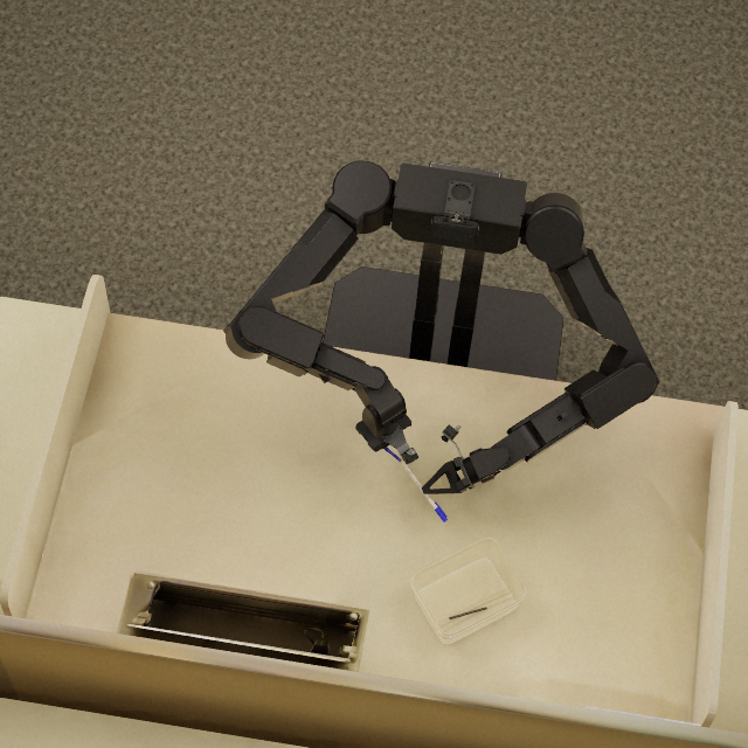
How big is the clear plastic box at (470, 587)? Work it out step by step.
Real span ≈ 21.2 cm
Edge pixels: (424, 613), (512, 566)
Span in pixels = √((512 - 424)² + (613 - 566)²) = 100 px
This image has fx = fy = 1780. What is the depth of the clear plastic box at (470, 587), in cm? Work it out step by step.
Distance from the camera = focal length × real span / span in pixels = 1780 × 21.2 / 100 = 377.4 cm
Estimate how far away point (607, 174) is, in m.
5.145
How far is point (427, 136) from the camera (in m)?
5.189
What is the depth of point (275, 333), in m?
3.509
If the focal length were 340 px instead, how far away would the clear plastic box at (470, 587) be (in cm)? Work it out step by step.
Distance from the camera = focal length × real span / span in pixels = 340 × 21.2 / 100 = 72.1 cm
